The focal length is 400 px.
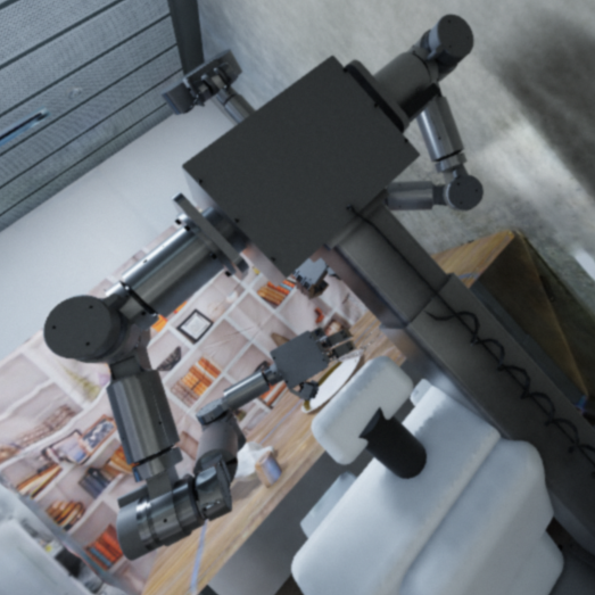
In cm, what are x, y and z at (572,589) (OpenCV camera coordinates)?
(54.3, 56.9, 78.0)

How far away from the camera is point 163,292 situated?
2.055 ft

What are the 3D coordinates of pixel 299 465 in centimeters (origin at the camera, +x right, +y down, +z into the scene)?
(1.5, 41.8, 106.9)

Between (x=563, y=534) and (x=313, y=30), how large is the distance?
1551 millimetres

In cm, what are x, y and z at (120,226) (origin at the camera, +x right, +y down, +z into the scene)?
(-97.9, -41.4, 239.3)

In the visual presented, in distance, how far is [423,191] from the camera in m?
0.908

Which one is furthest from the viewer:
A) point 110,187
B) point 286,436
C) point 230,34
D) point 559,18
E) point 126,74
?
point 110,187

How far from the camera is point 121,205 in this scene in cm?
240.0

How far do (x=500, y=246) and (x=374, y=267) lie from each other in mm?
730

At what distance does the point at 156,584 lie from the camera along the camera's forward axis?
1.226 meters

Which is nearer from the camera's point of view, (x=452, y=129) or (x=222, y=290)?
(x=452, y=129)

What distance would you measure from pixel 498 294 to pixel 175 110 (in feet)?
4.428

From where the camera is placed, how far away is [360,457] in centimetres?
251.5

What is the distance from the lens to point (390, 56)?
107.3 centimetres

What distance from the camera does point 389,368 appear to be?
63.7cm

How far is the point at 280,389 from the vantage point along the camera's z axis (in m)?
1.793

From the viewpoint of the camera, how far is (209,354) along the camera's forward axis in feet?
5.757

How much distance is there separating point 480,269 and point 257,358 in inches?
39.83

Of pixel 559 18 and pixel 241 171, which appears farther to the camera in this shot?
pixel 559 18

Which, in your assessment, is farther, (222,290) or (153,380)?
(222,290)

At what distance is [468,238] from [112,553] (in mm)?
1724

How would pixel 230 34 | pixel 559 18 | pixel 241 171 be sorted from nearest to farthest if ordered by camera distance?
1. pixel 241 171
2. pixel 559 18
3. pixel 230 34

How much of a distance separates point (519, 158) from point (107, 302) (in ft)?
3.287
